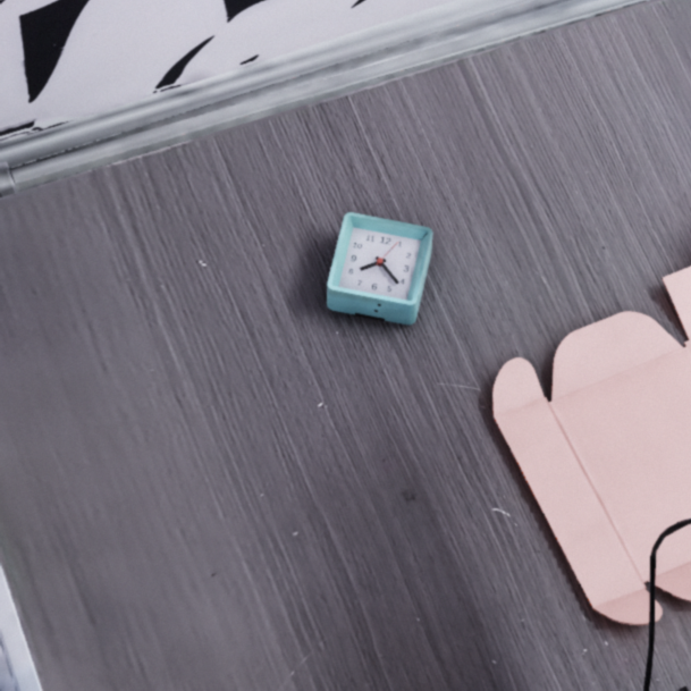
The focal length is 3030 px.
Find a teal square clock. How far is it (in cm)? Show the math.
Pixel: (368, 255)
Endpoints: (369, 318), (389, 219)
Size in pixels = sqrt((389 - 369)**2 + (318 - 219)**2) = 101 px
Real size ~ 6.7 cm
Depth = focal length * real size / size in pixels = 3030 * 6.7 / 101 = 201.0 cm
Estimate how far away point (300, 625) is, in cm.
189.5
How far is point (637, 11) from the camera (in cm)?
213.4
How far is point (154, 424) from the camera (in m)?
1.95
